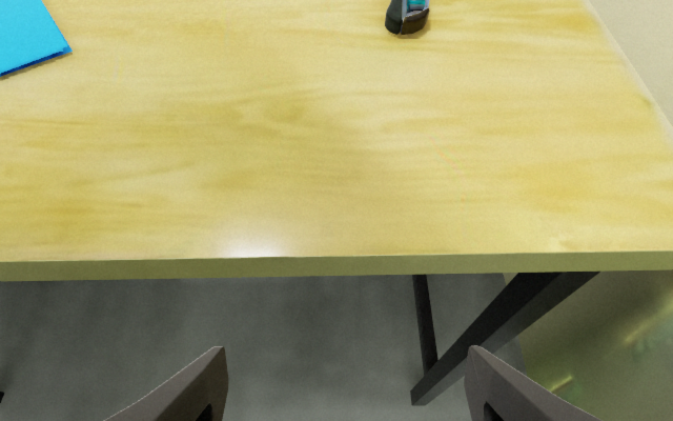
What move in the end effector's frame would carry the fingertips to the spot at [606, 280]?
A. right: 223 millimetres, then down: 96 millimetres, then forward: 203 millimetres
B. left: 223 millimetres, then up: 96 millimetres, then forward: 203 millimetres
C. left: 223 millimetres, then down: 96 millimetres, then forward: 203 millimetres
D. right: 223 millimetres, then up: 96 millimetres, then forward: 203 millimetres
A
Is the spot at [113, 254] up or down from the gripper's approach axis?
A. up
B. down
B
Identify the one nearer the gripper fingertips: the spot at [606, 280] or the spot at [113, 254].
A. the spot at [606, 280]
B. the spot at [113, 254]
B
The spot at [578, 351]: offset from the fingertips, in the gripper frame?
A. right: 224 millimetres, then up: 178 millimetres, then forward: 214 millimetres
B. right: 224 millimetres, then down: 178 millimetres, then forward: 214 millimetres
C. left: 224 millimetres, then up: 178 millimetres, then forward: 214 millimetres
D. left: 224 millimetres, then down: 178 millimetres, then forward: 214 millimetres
B
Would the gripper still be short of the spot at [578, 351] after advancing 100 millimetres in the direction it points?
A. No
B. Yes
B
